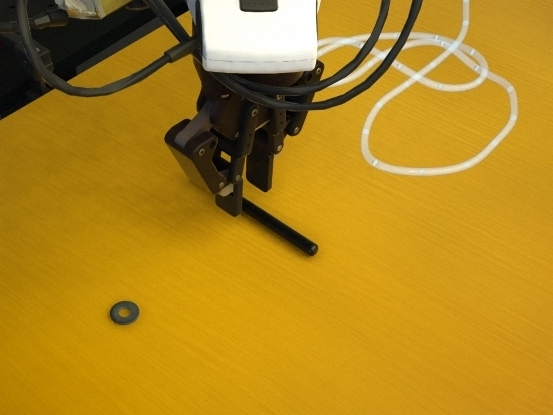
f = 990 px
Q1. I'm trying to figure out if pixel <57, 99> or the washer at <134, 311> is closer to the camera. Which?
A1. the washer at <134, 311>

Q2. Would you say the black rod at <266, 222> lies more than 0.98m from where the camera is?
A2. no

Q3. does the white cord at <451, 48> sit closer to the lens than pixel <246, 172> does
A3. no

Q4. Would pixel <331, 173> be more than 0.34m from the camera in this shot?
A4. yes

